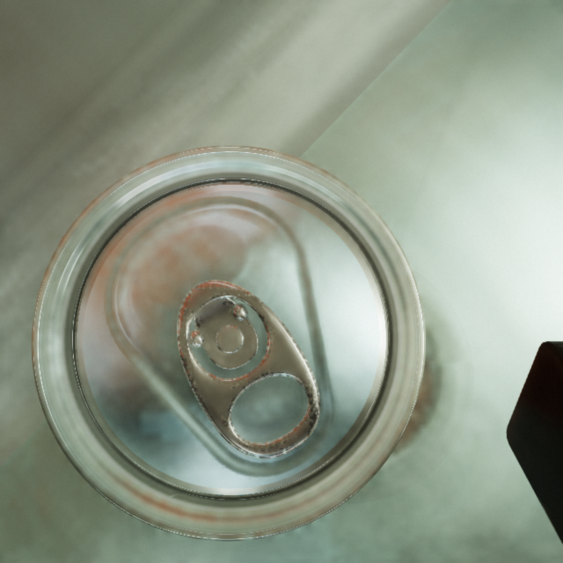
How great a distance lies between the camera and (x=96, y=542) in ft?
0.524

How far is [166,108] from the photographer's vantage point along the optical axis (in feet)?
0.473

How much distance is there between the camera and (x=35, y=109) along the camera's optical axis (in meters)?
0.111

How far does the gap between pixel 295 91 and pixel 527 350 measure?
0.418 feet

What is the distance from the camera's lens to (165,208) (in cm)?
6.4

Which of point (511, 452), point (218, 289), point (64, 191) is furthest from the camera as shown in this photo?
point (511, 452)

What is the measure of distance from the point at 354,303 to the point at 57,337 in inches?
1.65

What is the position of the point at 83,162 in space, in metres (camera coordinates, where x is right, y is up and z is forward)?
(-0.060, 0.036, 0.136)

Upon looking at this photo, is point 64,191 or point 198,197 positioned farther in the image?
point 64,191

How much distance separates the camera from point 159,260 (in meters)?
0.062

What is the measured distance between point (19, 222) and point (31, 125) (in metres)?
0.034

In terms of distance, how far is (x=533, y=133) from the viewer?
16.7 cm

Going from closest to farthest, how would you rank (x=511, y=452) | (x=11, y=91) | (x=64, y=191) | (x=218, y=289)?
(x=218, y=289), (x=11, y=91), (x=64, y=191), (x=511, y=452)

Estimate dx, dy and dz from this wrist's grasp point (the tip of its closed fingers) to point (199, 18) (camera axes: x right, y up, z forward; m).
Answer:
(-0.020, 0.087, 0.050)

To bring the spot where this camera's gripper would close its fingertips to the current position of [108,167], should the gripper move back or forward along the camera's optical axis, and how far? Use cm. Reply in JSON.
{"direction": "forward", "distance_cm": 6.2}

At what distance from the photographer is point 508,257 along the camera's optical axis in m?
0.166

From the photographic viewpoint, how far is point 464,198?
16.7 centimetres

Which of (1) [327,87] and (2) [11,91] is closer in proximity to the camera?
(2) [11,91]

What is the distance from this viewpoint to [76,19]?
10.1 cm

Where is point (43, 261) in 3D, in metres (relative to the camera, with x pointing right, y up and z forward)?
(-0.078, 0.007, 0.147)

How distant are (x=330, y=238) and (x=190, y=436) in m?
0.034

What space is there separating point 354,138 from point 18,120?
10.9 centimetres

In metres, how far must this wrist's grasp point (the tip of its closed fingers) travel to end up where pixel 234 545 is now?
0.118

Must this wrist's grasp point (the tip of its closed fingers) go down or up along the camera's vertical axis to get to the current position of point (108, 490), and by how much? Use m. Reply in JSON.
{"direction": "down", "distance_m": 0.018}

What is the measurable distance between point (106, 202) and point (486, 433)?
15.7cm

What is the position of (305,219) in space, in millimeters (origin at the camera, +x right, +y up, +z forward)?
(3, 9, 64)

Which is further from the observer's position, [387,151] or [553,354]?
[387,151]
